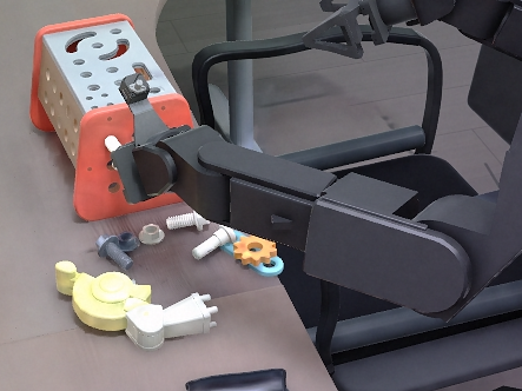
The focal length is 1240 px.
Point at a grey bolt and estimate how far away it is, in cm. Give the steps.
Pixel: (110, 246)
Opposite edges: (96, 240), (130, 258)
Size in the image = sqrt((130 - 96)^2 + (258 - 240)^2) = 38 px
Actual size ≈ 4.9 cm
Depth = focal length * actual size / size in the image = 1240 * 4.9 / 38 = 159.9 cm
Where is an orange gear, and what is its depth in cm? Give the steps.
Pixel: (259, 256)
Opposite edges: (233, 250), (276, 250)
Size in the image = 276 - 233 = 43 px
Actual size ≈ 5.4 cm
Depth = focal length * actual size / size in the image = 1240 * 5.4 / 43 = 155.7 cm
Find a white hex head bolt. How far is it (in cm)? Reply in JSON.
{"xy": [180, 220], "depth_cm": 157.7}
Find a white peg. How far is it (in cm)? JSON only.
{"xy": [228, 232], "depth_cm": 153.7}
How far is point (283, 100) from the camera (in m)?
3.203
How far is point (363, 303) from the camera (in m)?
1.847
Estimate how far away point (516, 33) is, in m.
1.545
